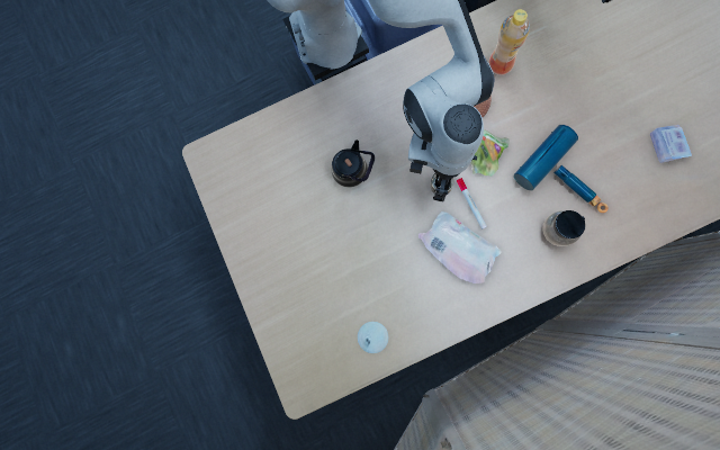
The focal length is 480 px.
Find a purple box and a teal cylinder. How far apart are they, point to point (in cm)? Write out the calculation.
Purple box: at (664, 142), depth ≈ 119.6 cm
Teal cylinder: at (560, 144), depth ≈ 117.8 cm
Gap in the image plane ≈ 26.8 cm
Depth gap = 119.6 − 117.8 = 1.8 cm
Distance = √(gap in the image plane² + depth gap²) = √(26.8² + 1.8²) = 26.9 cm
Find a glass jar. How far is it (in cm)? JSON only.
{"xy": [550, 219], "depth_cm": 114.3}
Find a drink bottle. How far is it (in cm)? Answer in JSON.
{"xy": [513, 41], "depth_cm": 111.8}
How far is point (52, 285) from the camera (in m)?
2.012
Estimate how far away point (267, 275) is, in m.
1.236
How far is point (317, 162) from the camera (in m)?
1.284
